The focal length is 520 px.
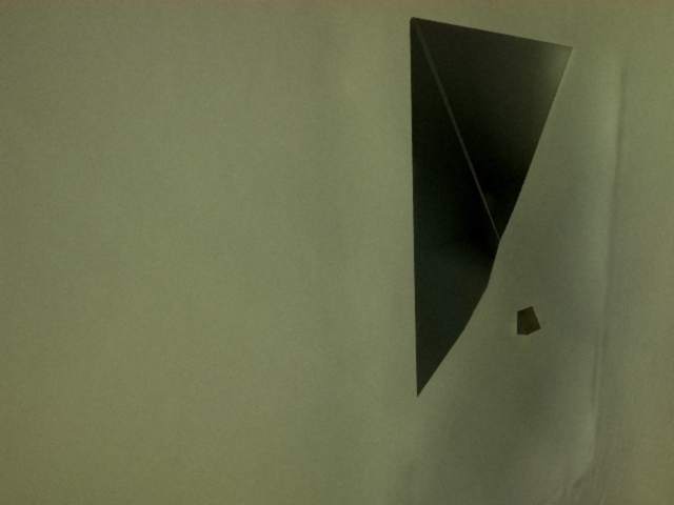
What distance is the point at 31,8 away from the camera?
56 millimetres

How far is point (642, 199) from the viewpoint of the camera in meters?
0.17

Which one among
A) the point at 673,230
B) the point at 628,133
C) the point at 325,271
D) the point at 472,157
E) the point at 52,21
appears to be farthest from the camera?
the point at 673,230

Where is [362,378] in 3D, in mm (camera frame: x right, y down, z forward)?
(5, 24, 97)

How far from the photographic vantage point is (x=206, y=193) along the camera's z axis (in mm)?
72

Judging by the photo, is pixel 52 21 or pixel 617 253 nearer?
pixel 52 21

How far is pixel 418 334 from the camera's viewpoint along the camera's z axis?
105 mm

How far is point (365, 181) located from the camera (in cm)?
9.1

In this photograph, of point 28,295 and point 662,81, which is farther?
point 662,81

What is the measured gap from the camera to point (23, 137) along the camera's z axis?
2.27 inches

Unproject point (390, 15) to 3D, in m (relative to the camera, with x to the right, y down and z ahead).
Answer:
(0.009, -0.041, 0.089)

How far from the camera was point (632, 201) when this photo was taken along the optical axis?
16.2 cm

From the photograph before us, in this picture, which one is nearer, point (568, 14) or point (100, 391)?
point (100, 391)

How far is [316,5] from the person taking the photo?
0.08 metres

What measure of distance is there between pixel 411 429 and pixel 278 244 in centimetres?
5.3

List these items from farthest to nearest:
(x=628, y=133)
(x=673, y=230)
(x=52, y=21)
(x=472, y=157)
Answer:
(x=673, y=230)
(x=628, y=133)
(x=472, y=157)
(x=52, y=21)

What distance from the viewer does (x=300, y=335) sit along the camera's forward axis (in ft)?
0.28

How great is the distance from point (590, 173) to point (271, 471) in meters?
0.11

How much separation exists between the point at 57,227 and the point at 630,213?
16.1cm

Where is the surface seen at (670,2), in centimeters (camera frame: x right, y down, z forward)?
(10.3, -7.7, 15.9)

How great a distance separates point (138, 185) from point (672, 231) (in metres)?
0.19

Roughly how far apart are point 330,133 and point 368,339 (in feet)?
0.13

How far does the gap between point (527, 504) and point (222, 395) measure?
10.9 centimetres
